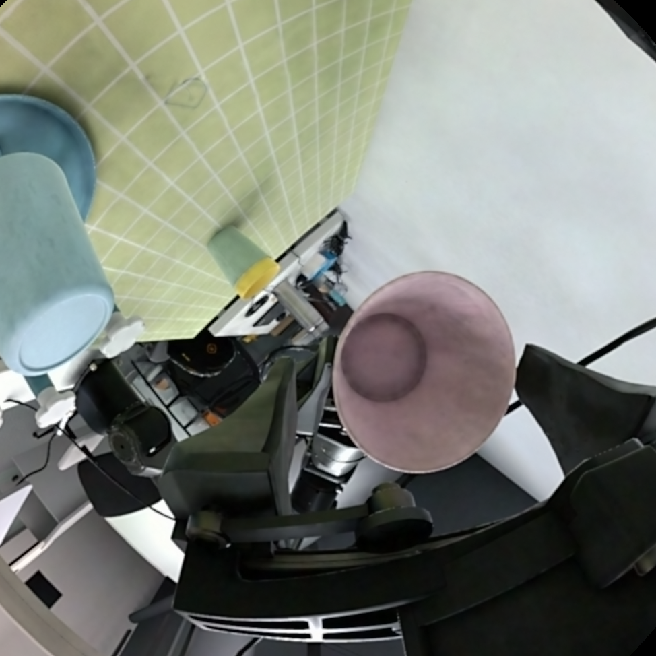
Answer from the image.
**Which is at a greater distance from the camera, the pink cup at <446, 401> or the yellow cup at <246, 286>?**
yellow cup

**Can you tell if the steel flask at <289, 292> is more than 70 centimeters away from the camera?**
Yes

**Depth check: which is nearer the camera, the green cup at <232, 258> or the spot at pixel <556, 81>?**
spot at pixel <556, 81>

